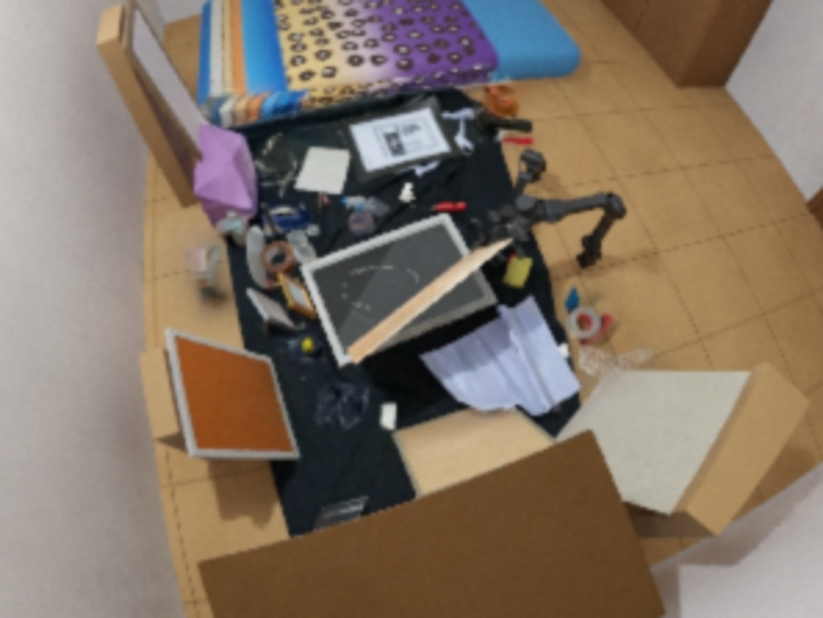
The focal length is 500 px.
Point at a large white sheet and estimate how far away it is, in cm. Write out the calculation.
Position in the image: (502, 375)
Edge pixels: (477, 330), (527, 410)
Size in the image = √((527 − 477)² + (410 − 330)²) = 94 px
True size ≈ 34.2 cm
Depth = focal length × true size ÷ size in the image = 500 × 34.2 ÷ 94 = 181.9 cm
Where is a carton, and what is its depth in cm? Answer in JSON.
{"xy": [763, 389], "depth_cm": 107.3}
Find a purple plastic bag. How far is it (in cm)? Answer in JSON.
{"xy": [236, 195], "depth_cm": 174.1}
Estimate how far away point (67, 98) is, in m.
1.332
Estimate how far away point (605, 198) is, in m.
1.534
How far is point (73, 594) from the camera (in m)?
0.817
